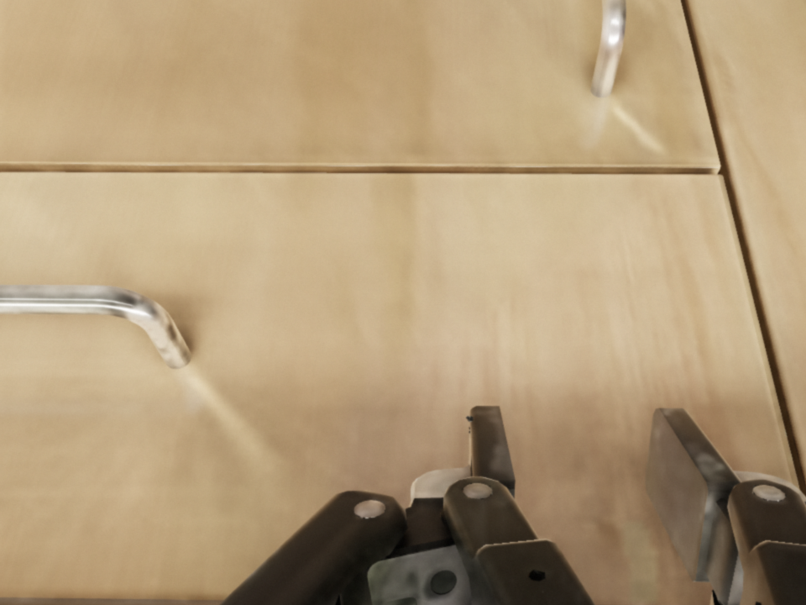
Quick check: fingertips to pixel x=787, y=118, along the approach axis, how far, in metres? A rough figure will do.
0.13 m
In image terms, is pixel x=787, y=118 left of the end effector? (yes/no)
no
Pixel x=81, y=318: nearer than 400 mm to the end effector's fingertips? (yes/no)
yes
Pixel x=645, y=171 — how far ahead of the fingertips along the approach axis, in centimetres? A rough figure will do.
12 cm
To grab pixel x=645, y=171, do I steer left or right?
right
